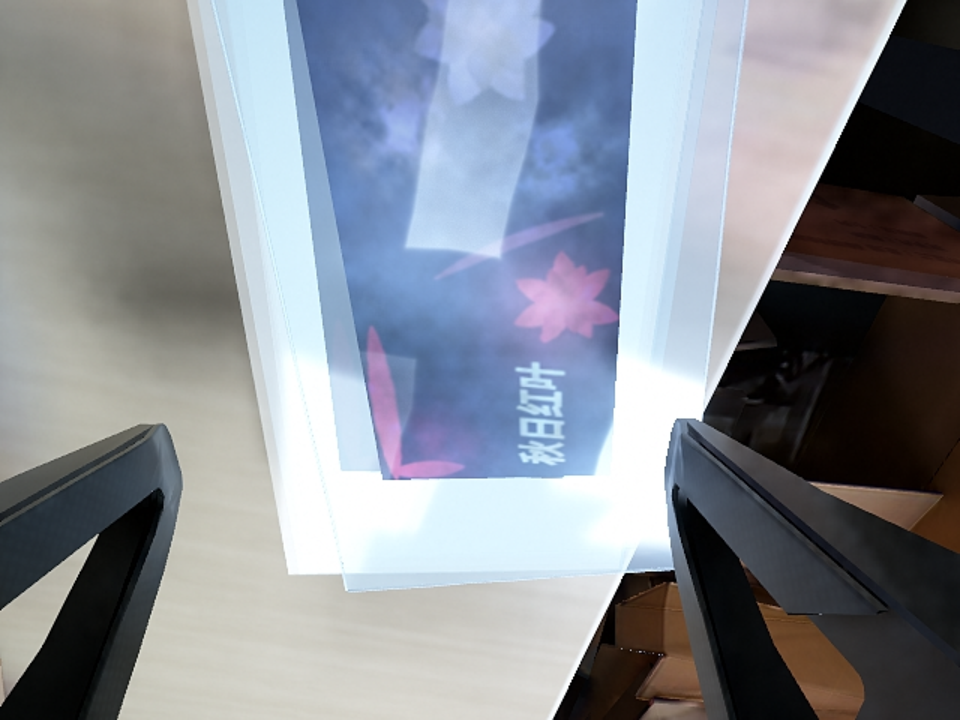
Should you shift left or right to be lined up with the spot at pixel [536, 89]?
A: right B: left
A
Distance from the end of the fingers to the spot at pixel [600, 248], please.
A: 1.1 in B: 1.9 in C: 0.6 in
B
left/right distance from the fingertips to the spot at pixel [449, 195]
0.2 in right
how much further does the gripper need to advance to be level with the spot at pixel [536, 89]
0.7 in
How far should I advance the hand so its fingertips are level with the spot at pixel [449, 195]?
0.7 in
